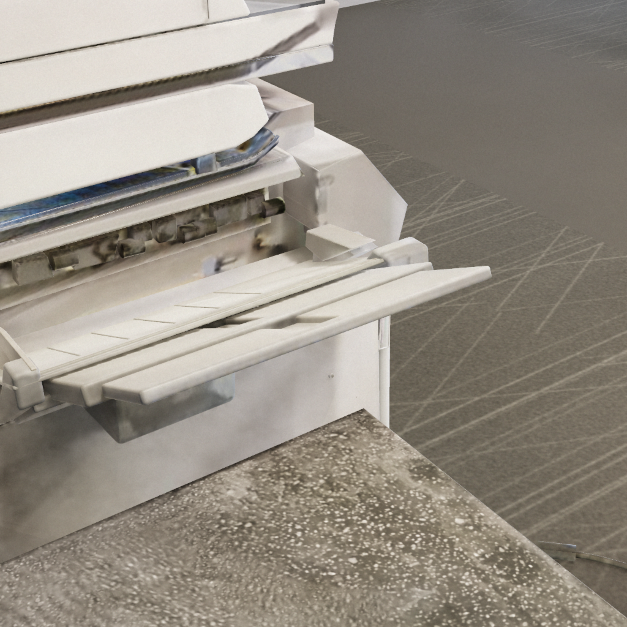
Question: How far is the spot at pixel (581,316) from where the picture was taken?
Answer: It's 250.8 cm away.

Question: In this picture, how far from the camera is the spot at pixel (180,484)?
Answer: It's roughly 109.9 cm from the lens.

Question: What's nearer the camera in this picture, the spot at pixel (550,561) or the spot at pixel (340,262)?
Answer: Going with the spot at pixel (550,561).

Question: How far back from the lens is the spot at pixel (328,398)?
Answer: 117.2 cm, roughly.

